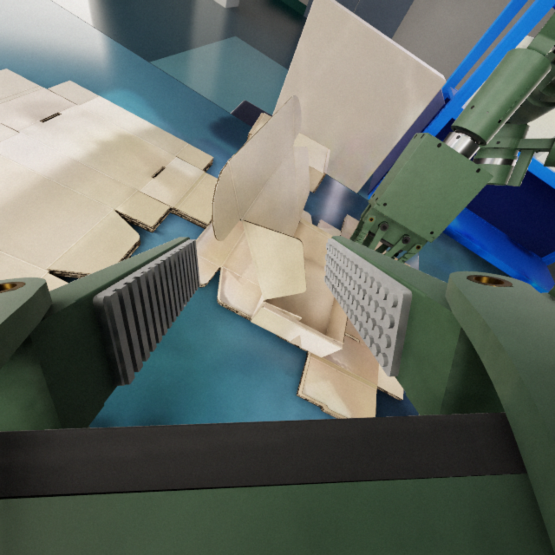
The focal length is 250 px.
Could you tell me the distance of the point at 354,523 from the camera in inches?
0.59

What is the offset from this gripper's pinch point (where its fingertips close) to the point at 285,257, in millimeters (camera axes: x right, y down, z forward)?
(15, -11, 125)

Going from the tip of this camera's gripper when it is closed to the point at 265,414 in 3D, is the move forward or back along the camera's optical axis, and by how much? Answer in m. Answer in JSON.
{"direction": "forward", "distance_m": 0.182}

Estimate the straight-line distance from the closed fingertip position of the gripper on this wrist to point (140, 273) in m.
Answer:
0.06

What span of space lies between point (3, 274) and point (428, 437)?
1.253ft

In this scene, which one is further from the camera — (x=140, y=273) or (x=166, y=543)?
(x=140, y=273)

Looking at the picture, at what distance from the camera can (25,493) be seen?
17mm

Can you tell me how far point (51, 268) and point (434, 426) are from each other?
37.2cm

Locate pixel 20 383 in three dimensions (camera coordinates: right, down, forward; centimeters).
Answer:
(-3.8, 1.6, 3.8)

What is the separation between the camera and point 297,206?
38.4 centimetres

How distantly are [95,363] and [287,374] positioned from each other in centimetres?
31.3

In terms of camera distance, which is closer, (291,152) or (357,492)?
(357,492)

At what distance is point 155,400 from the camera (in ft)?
0.88

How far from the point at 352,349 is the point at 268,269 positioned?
0.21m

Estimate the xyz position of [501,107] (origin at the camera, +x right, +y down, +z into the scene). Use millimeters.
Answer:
(225, -170, 255)

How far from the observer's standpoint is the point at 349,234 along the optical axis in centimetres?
53.4

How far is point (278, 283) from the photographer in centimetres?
27.6

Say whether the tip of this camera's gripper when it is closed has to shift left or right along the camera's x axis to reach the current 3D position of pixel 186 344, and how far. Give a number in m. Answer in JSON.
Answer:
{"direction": "left", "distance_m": 0.103}

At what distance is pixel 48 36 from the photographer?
518 mm

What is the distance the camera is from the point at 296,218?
38.8cm

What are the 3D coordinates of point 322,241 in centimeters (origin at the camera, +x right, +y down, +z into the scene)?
(7.4, -6.0, 42.2)

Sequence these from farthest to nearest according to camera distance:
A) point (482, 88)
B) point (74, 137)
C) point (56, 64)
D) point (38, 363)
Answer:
point (56, 64) > point (74, 137) > point (482, 88) > point (38, 363)

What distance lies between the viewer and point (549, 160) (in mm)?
440

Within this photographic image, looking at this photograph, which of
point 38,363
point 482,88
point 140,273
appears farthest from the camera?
point 482,88

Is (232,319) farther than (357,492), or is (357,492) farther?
(232,319)

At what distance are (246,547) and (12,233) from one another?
40.7 cm
